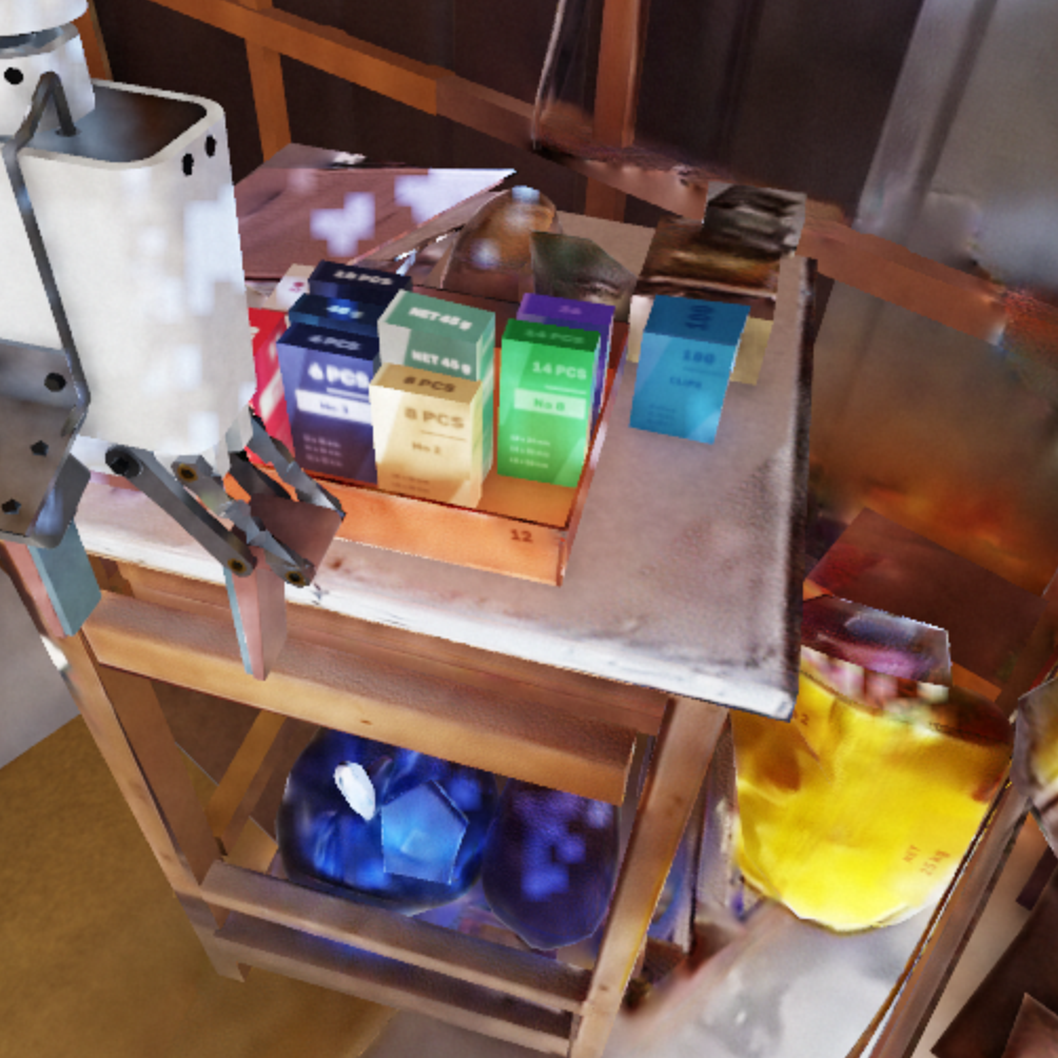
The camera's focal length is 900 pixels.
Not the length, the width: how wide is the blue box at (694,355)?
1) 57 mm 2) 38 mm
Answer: 1) 57 mm
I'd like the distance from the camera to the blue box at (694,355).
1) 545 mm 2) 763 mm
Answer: 1) 545 mm
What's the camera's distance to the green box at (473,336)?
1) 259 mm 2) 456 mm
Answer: 2) 456 mm
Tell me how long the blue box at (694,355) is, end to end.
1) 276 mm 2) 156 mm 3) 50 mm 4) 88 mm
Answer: 4) 88 mm
